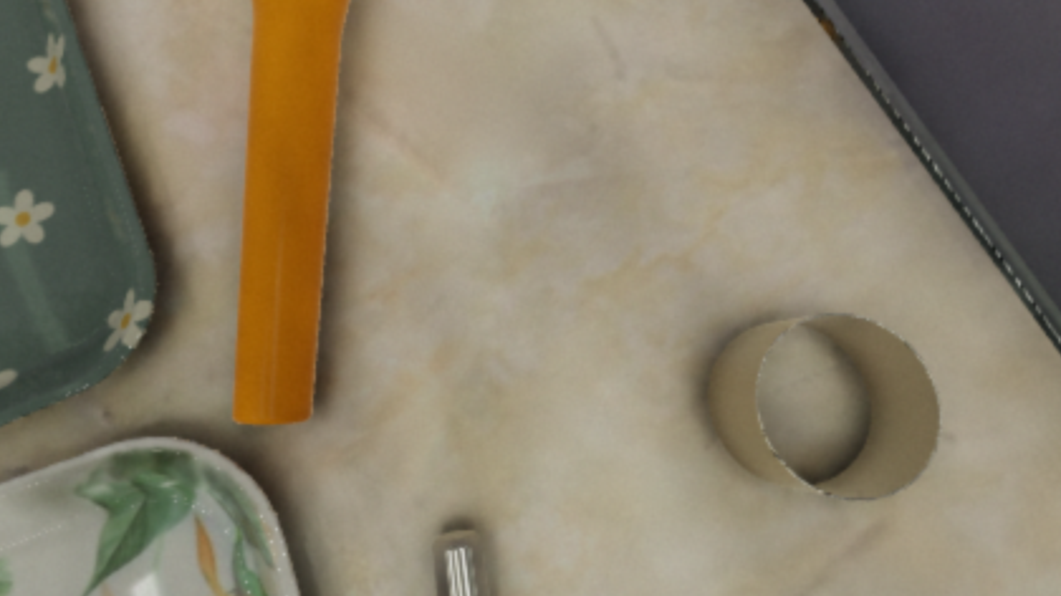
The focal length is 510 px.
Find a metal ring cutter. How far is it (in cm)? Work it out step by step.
Pixel: (893, 412)
Endpoints: (806, 492), (845, 313)
Span in the image = √((845 - 806)² + (492 - 313)²) = 183 px
Physical span ≈ 7.0 cm
Distance from the camera = focal length × physical span / span in the image = 510 × 7.0 / 183 = 19.5 cm
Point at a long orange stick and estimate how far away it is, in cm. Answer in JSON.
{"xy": [284, 352], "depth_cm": 19.3}
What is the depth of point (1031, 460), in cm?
21.4
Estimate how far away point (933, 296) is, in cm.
22.6
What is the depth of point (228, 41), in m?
0.25
